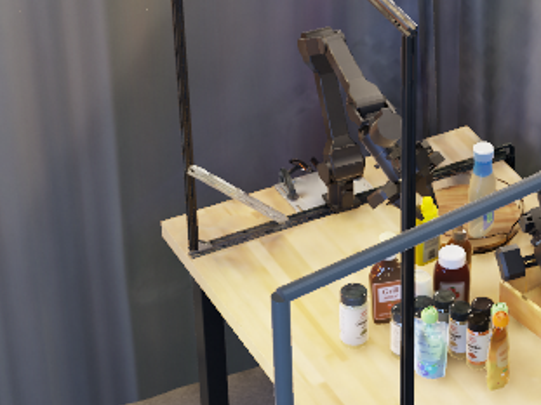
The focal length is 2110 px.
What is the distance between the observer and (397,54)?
4999mm

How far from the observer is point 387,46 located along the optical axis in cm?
497.7

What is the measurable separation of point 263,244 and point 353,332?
405 mm

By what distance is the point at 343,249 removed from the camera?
4430 mm

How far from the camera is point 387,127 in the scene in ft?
13.510

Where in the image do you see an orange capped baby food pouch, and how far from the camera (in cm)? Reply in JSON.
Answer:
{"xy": [498, 372], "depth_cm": 402.3}

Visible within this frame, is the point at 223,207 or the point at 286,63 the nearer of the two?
the point at 223,207

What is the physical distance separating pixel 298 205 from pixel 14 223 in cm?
70.4

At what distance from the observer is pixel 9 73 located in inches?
181.40

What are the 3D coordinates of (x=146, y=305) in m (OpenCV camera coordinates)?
(-0.300, 0.249, 5.115)

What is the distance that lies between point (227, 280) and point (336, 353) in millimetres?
330

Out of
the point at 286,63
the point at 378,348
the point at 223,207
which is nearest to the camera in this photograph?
the point at 378,348

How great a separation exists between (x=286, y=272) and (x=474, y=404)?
0.559 m

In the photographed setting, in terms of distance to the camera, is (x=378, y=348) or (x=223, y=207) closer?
(x=378, y=348)

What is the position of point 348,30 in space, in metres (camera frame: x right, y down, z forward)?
(0.182, -0.400, 4.902)

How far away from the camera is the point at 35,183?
4798 millimetres

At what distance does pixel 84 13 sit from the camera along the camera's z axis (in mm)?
4606

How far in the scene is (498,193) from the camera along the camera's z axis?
2668mm
